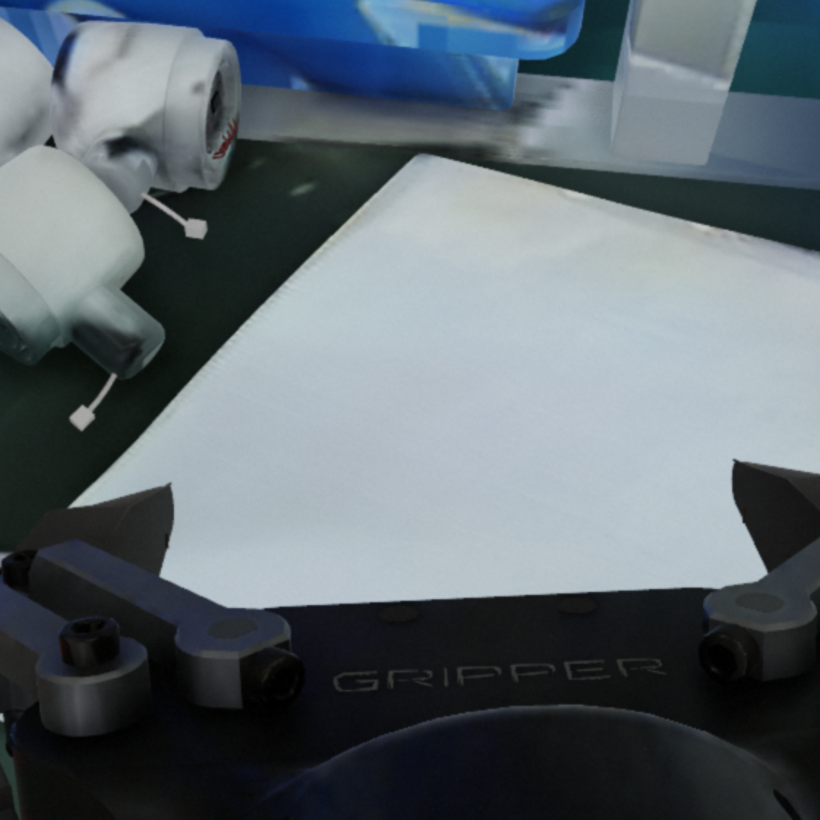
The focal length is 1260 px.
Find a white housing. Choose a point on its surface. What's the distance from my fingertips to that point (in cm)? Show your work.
Where the fingertips would meet: pixel (450, 465), depth ≈ 23.6 cm
White housing: pixel (105, 116), depth ≈ 44.0 cm
Ahead = object depth − fingertip depth = 44.0 − 23.6 = 20.4 cm
Right of the fingertips ≈ -12.3 cm
Down from the fingertips ≈ -11.1 cm
Straight-line distance = √(ahead² + right² + down²) = √(20.4² + (-12.3)² + (-11.1)²) = 26.3 cm
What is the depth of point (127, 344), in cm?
41.9
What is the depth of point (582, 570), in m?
0.408
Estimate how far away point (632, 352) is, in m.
0.448
